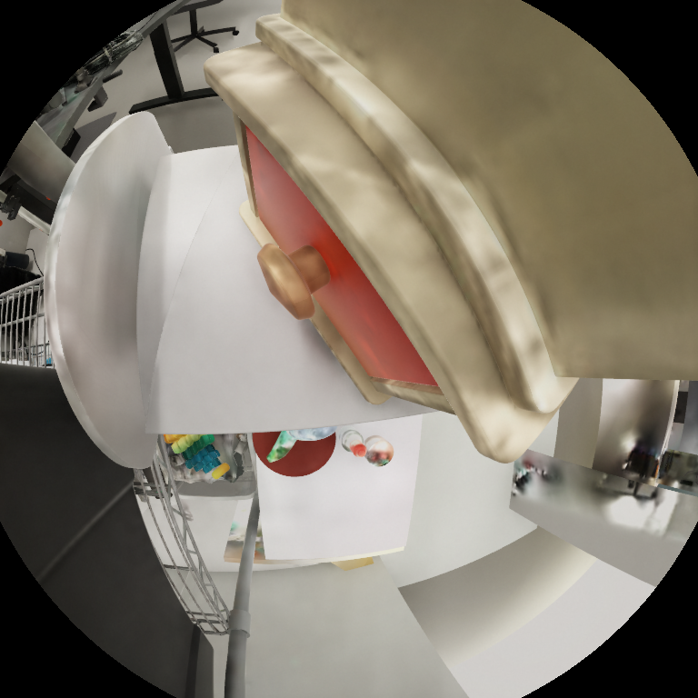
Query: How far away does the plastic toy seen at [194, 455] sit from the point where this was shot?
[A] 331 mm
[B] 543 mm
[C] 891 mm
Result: [B] 543 mm
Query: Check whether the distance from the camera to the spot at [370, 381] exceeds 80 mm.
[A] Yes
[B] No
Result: [A] Yes
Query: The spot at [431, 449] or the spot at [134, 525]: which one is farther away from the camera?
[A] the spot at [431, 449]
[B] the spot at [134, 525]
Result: [A] the spot at [431, 449]
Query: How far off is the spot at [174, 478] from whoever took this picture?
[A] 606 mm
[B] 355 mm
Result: [A] 606 mm
